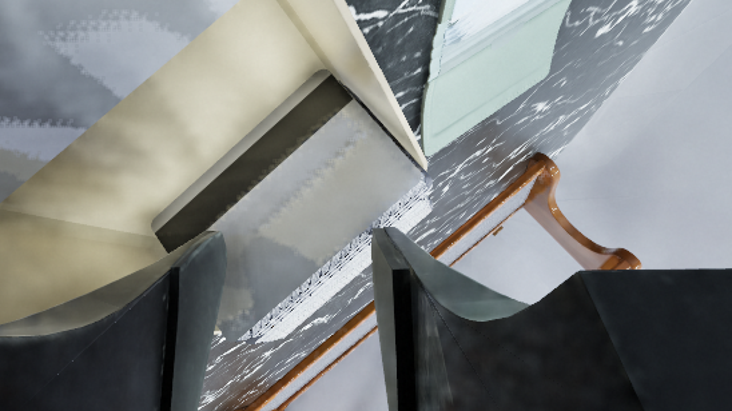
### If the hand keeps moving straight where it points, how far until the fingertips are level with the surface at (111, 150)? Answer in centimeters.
Looks like 1 centimeter.

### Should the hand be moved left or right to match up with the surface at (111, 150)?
Left for the surface at (111, 150).

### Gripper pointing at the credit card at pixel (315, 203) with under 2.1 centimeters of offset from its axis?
Yes

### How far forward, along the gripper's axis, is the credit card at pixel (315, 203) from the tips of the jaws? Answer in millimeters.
Close to 14 millimeters.

